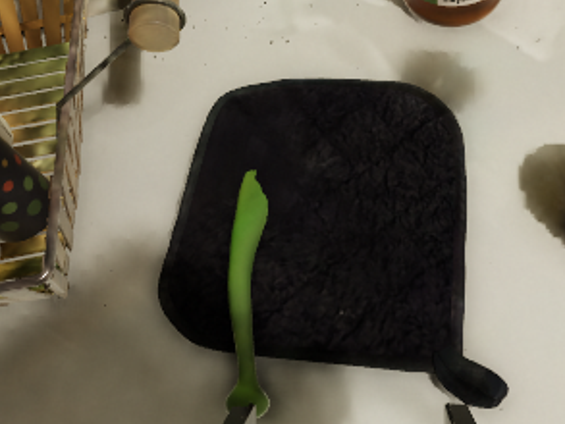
[request] Give me the range from the camera to point (116, 147). In millimeters, please. Number only.
[reply] 402
[request] which is nearer, the brown wicker basket @ (153, 20) or the green utensil @ (251, 199)
[reply] brown wicker basket
[request] How far from the camera would you say point (37, 132) is, in millimeters? Number only.
[reply] 418
[request] What is the Euclidean distance between the green utensil @ (251, 199) and the brown wicker basket @ (153, 20), in millimeters? Number only.
[reply] 126
[request] Point (301, 103) — depth, in millimeters? Number only.
[reply] 367
